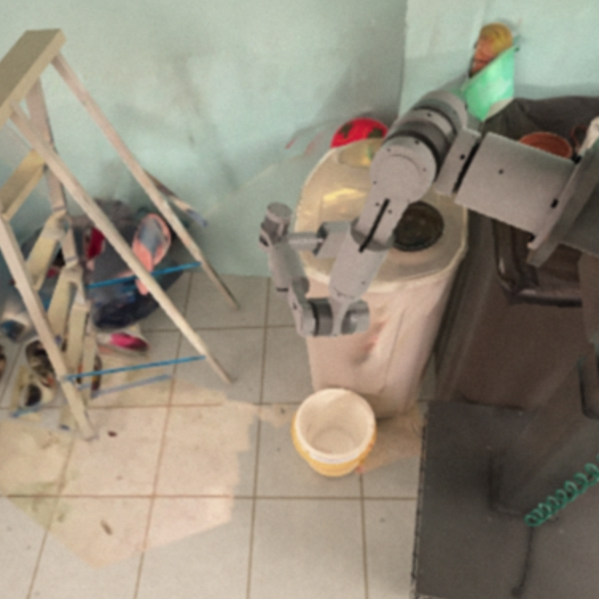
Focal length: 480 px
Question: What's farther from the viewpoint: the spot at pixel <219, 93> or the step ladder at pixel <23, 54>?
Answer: The spot at pixel <219, 93>

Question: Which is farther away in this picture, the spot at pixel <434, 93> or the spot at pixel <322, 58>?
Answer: The spot at pixel <322, 58>

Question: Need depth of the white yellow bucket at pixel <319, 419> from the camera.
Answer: 1.93 metres

